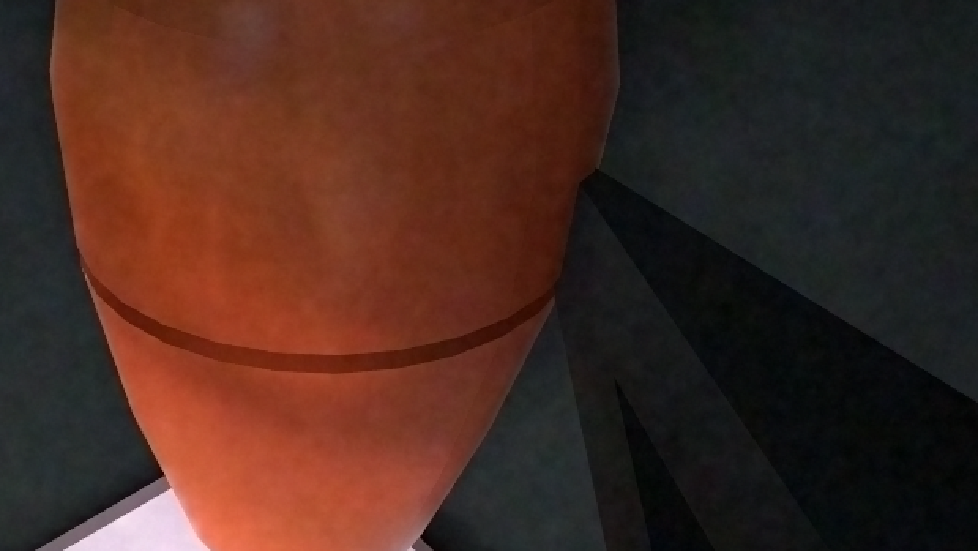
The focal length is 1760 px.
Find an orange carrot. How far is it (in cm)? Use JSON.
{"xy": [332, 89], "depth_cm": 11.5}
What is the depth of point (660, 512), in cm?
11.6
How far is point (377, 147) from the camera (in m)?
0.12
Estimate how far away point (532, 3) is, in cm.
11.5
